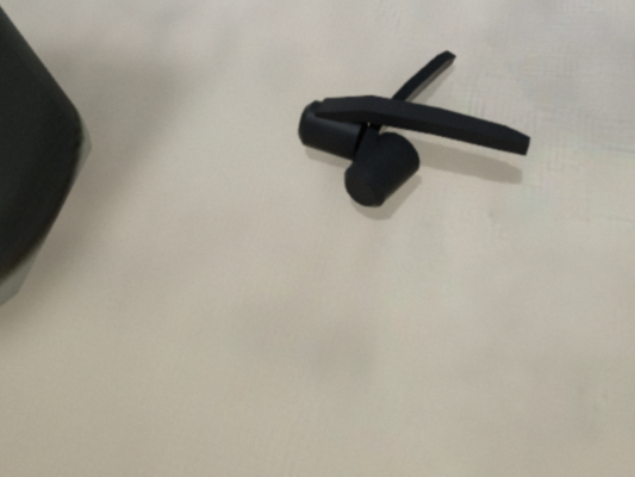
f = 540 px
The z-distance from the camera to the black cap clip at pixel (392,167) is 0.11 m.
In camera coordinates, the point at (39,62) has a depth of 0.12 m.
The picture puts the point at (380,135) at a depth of 0.12 m.
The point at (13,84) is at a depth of 0.11 m.
